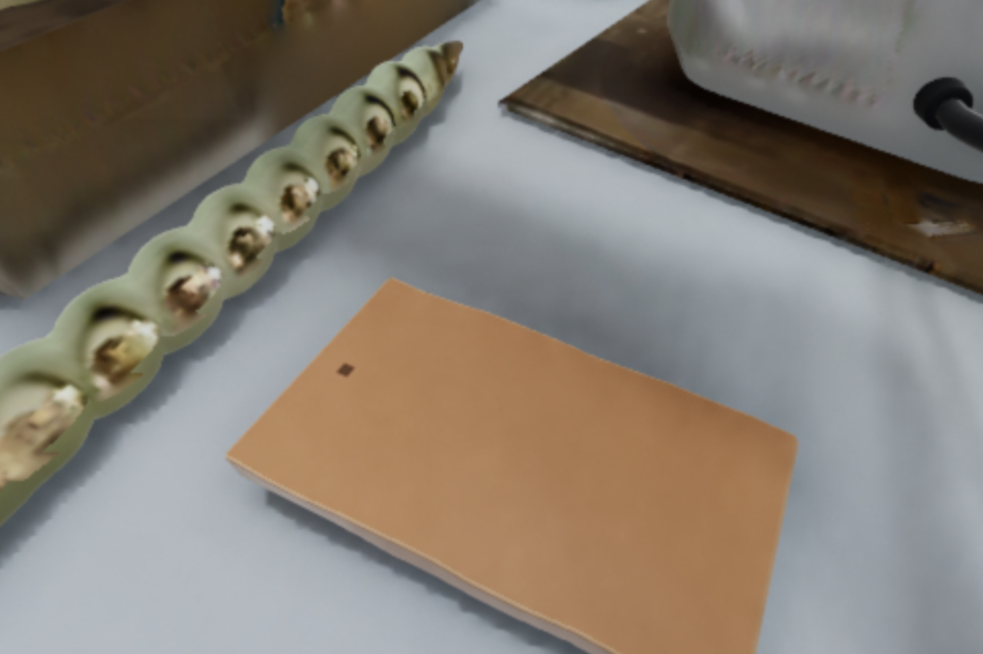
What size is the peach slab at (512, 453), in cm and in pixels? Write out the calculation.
True span ~ 9.0 cm
Opposite edges: (320, 351), (768, 588)
Span in the image = sqrt((768 - 320)**2 + (588 - 351)**2) = 507 px
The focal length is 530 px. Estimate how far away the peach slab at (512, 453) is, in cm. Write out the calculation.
Distance = focal length * true span / span in the image = 530 * 9.0 / 507 = 9.4 cm
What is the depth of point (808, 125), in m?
0.186
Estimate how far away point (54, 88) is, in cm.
11.7
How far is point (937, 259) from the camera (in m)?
0.148
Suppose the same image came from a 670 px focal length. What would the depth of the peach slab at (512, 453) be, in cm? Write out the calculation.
Distance = focal length * true span / span in the image = 670 * 9.0 / 507 = 11.9 cm
